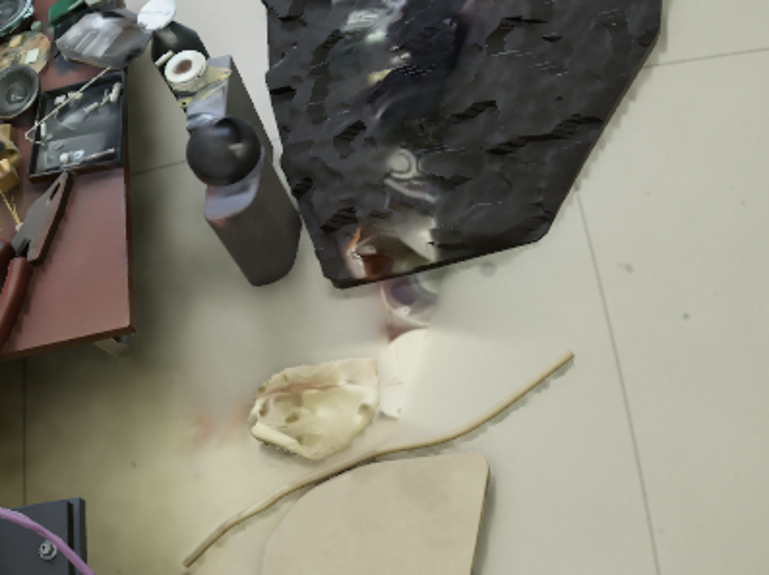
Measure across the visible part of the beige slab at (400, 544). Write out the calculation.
Real size ≈ 19.7 cm
Edges: (261, 566), (480, 533)
Size in pixels = √((480 − 261)² + (566 − 533)²) = 221 px
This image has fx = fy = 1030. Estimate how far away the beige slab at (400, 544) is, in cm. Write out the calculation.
Distance from the camera = focal length × real size ÷ size in pixels = 1030 × 19.7 ÷ 221 = 91.8 cm
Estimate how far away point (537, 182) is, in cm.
95.7
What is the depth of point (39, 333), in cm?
84.7
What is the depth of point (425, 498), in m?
0.895
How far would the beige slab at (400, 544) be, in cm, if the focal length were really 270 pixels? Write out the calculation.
Distance from the camera = focal length × real size ÷ size in pixels = 270 × 19.7 ÷ 221 = 24.1 cm
